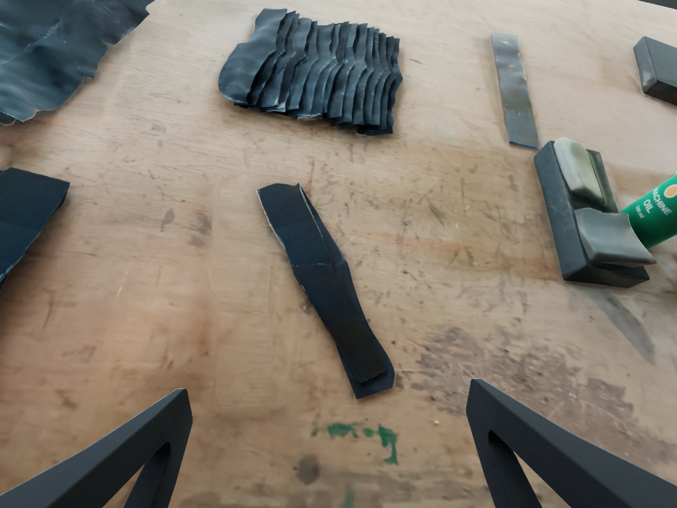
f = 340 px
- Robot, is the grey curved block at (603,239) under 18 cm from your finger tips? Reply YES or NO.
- NO
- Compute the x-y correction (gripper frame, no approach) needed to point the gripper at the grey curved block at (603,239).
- right 26.4 cm and down 2.3 cm
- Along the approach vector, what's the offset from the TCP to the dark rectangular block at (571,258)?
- 22.2 cm
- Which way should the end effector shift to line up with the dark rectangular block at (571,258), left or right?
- right
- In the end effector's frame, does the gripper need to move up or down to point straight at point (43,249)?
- down
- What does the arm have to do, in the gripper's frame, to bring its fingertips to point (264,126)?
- left 7.0 cm, up 7.7 cm and forward 32.0 cm
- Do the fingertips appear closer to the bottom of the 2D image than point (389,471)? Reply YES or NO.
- NO
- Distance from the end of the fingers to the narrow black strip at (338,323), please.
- 16.7 cm
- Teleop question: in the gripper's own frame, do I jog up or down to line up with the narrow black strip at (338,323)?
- down
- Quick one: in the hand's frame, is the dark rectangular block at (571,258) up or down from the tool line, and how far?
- down 4.5 cm
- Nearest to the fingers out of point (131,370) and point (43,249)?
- point (131,370)
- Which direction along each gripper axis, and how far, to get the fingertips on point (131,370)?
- left 14.0 cm, down 8.1 cm and forward 11.1 cm
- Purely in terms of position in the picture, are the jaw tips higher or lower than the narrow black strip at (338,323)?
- lower
